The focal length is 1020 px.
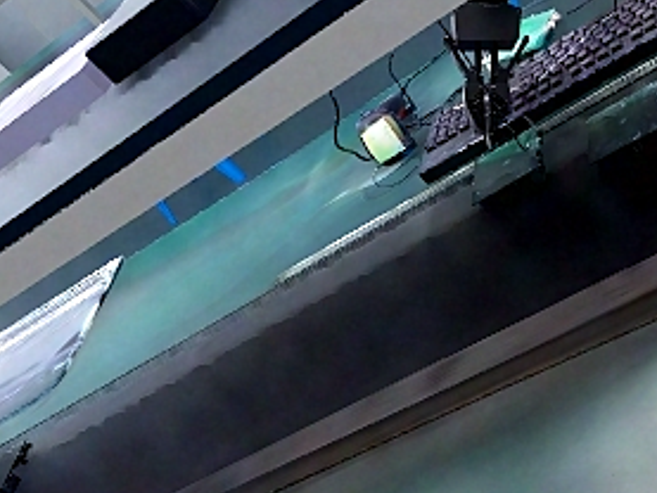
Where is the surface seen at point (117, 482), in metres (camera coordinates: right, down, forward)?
(-0.258, 0.291, 1.381)

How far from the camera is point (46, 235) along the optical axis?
35.96 inches

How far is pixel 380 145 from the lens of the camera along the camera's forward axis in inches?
56.14

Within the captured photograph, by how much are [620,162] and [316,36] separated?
0.451 metres

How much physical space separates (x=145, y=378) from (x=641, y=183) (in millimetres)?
832

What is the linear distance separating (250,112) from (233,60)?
45mm

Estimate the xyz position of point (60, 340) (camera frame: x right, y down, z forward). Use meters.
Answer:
(-0.458, 0.156, 1.902)

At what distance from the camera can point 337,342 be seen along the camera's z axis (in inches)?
48.15

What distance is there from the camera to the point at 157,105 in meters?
0.839

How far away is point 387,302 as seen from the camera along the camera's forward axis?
1204mm

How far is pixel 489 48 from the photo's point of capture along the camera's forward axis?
1.200m

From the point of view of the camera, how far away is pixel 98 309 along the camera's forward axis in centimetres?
189.8

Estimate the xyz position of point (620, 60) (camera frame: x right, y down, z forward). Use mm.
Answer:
(341, -217, 1152)

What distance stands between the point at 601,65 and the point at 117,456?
2.654 feet

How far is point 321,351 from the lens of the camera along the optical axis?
1.236m

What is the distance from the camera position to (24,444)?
1644 millimetres
